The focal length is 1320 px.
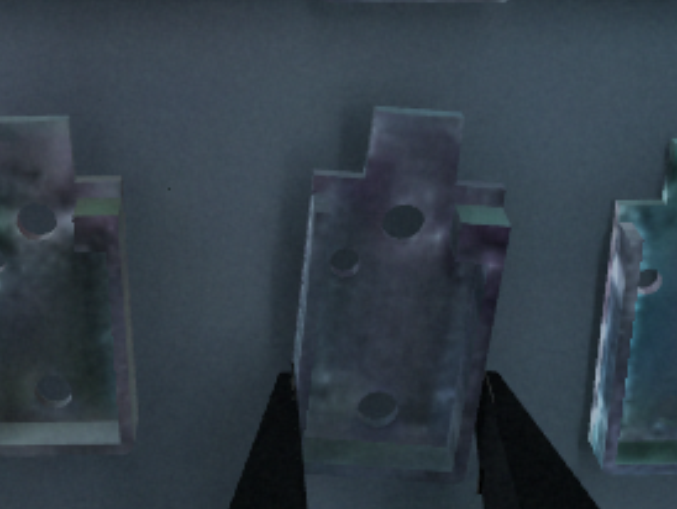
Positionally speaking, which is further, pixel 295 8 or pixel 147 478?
pixel 147 478

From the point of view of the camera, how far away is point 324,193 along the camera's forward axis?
0.13 meters

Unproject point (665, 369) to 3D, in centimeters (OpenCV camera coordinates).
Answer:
(3.7, 1.3, 15.1)

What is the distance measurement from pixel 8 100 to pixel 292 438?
4.7 cm

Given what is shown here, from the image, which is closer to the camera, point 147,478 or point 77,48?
point 77,48

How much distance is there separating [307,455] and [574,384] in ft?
0.12

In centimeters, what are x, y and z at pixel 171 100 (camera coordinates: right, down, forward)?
(-1.7, -1.6, 13.7)

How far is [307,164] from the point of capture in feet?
0.46

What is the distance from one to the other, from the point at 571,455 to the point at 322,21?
61 mm

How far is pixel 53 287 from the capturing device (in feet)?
0.47

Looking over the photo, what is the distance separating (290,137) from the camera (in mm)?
140

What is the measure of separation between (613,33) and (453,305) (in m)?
0.03

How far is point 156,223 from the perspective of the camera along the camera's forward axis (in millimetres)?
143

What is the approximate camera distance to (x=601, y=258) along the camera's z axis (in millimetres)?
148

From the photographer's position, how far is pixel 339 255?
0.479ft

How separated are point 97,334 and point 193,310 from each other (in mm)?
11

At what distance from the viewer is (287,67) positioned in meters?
0.14

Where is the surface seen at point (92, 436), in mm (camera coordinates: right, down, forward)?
(-28, 21, 147)

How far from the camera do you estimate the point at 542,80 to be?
0.14 m

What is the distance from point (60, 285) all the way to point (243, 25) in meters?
0.04
